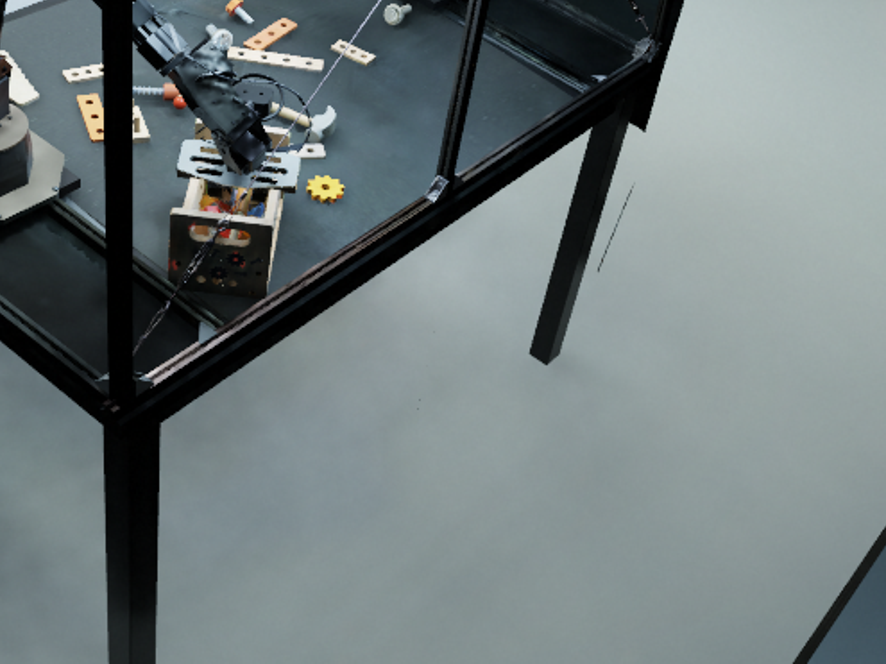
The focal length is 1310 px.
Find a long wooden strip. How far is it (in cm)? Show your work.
Pixel: (258, 59)
Edges: (227, 52), (322, 66)
Apparent size = √((322 − 227)² + (66 − 52)²) = 96 px
Real size ≈ 15.2 cm
Depth = focal length × real size ÷ apparent size = 1310 × 15.2 ÷ 96 = 207.4 cm
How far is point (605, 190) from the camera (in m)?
2.537
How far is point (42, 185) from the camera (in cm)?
176.3
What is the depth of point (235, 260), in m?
1.687
